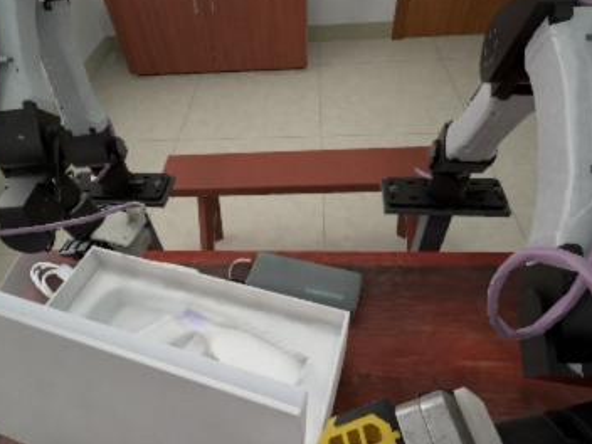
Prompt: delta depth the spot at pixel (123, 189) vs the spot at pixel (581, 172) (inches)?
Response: 18.9

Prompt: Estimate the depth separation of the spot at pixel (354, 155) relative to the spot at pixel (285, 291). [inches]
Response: 27.2

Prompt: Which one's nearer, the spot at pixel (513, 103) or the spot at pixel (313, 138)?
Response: spot at pixel (513, 103)

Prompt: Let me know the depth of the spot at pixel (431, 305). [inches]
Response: 23.4

